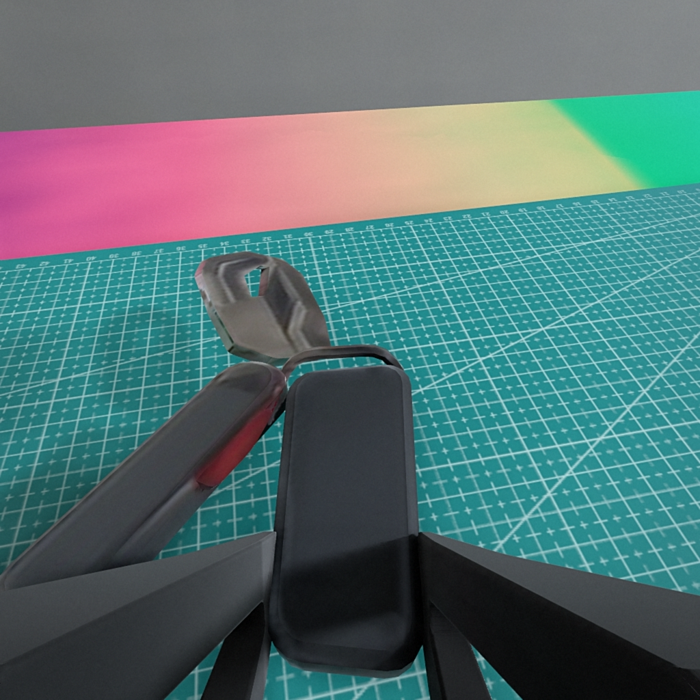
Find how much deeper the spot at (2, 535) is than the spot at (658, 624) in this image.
4.0 inches
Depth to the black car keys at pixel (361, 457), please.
4.1 inches
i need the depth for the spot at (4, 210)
10.2 inches
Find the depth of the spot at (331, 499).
3.9 inches
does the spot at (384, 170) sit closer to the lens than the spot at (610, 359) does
no
